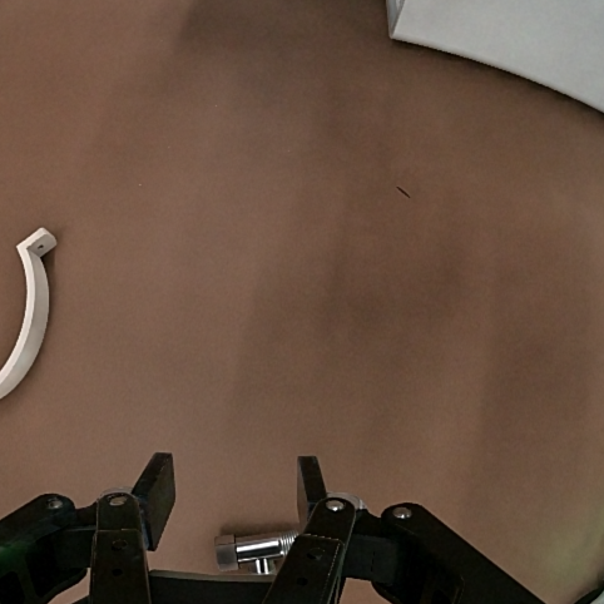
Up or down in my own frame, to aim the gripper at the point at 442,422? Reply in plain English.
It's down.

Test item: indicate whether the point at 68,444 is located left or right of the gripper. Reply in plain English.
From what I can see, left.

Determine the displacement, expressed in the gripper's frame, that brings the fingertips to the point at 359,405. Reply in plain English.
You'd move 78 millimeters right, 15 millimeters down and 134 millimeters forward.

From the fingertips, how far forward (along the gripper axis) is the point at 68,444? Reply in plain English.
Roughly 121 millimeters.

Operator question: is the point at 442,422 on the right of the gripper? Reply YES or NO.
YES

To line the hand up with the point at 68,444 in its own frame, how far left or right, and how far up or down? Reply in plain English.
To line the gripper up with the point at 68,444 in its own frame, it should move 138 millimeters left and 46 millimeters down.

